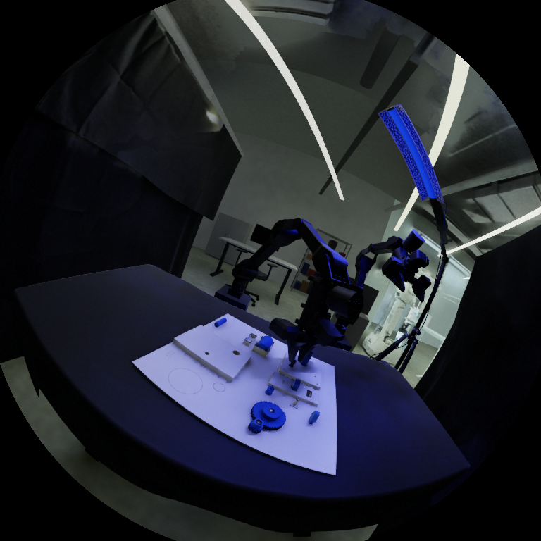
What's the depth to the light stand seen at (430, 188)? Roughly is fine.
50 centimetres
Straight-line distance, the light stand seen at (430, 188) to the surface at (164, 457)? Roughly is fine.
95 centimetres
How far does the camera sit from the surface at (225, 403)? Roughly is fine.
28 centimetres
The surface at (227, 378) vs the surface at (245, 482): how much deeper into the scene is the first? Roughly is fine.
19 centimetres
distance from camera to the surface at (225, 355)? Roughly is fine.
39 centimetres
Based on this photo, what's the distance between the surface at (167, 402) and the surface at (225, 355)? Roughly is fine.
17 centimetres
